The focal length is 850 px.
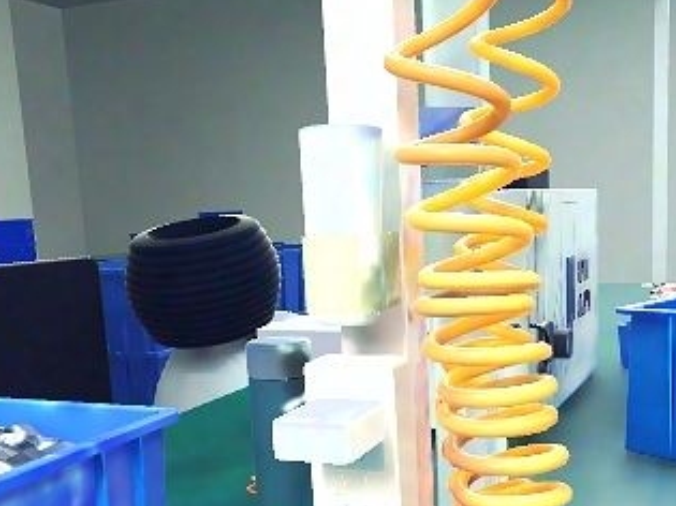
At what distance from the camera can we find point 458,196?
0.447 meters

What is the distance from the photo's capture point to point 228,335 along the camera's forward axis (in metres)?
1.740

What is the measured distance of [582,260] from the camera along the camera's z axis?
49.67 inches

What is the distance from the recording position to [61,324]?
5.461 ft

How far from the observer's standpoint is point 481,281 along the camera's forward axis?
39.4 cm

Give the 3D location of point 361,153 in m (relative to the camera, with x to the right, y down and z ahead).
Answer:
(0.013, -0.051, 0.457)

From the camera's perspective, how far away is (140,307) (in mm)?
1742

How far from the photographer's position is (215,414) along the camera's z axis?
4.080ft

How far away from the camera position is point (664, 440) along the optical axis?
2.918 ft

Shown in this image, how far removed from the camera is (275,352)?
769mm
